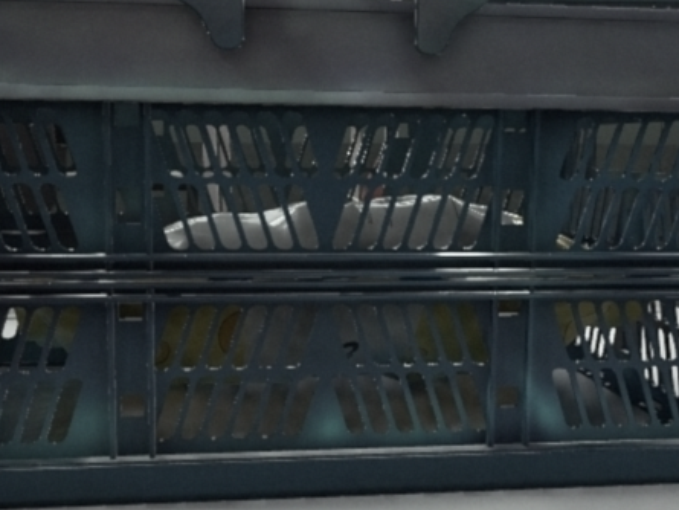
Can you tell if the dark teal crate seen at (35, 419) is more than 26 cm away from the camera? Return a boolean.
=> true
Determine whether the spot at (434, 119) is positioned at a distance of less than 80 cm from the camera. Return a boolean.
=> true
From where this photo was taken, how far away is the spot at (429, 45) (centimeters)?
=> approx. 30.4 cm
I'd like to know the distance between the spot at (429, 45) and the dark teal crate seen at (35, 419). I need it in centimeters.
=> approx. 21.4 cm
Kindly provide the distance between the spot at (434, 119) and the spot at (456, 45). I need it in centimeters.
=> approx. 19.4 cm
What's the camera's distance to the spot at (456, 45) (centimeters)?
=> approx. 30.8 cm
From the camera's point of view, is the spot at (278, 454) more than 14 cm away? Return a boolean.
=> true
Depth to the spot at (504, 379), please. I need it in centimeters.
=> approx. 32.9 cm
